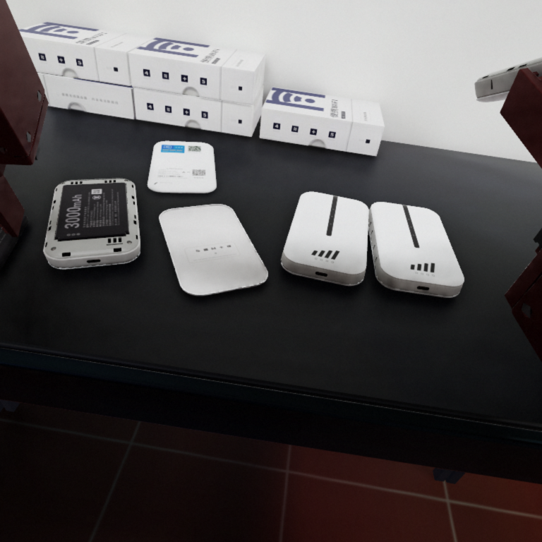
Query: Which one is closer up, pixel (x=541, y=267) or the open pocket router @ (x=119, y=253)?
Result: Pixel (x=541, y=267)
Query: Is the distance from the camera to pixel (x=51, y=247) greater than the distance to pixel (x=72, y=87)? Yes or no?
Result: No
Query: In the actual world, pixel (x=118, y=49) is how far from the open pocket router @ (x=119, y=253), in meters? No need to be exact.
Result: 0.29 meters
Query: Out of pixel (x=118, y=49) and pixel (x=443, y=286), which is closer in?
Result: Pixel (x=443, y=286)
